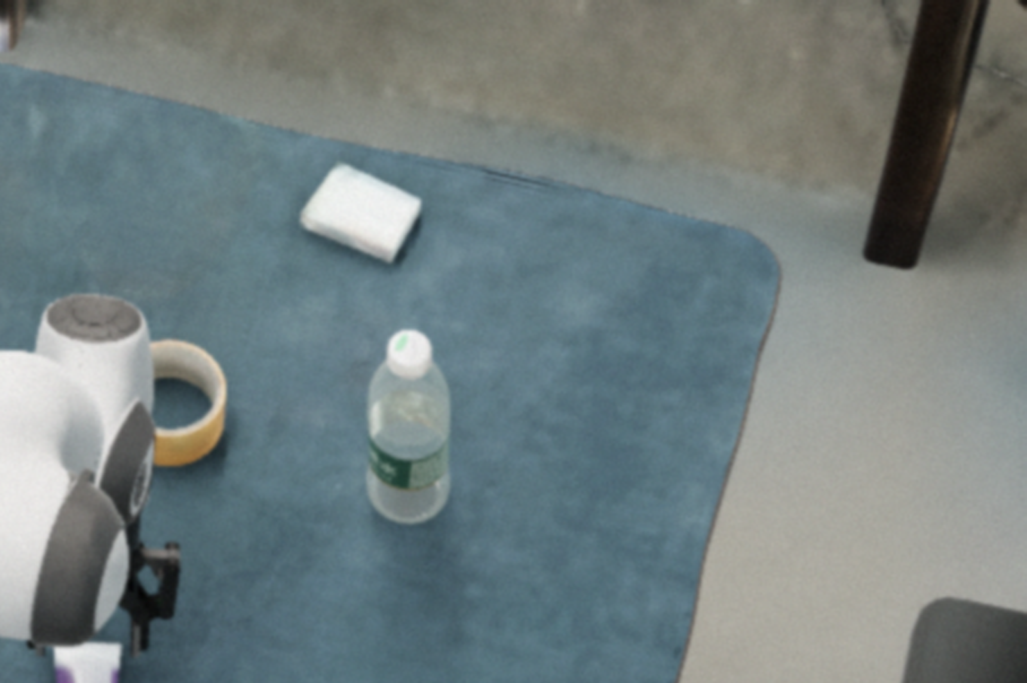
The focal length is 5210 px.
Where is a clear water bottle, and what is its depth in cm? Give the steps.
Position in the image: (406, 457)
Edge pixels: (369, 441), (450, 441)
Size in pixels = 450 - 369 = 81 px
Real size ≈ 6.3 cm
Distance = focal length × real size / size in pixels = 5210 × 6.3 / 81 = 405.2 cm
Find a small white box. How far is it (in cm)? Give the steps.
Position in the image: (351, 215)
Edge pixels: (316, 192), (407, 234)
Size in pixels = √((407 - 316)² + (234 - 192)²) = 100 px
Real size ≈ 8.2 cm
Distance = focal length × real size / size in pixels = 5210 × 8.2 / 100 = 427.2 cm
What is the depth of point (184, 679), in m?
4.04
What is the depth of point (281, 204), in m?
4.26
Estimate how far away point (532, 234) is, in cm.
425.6
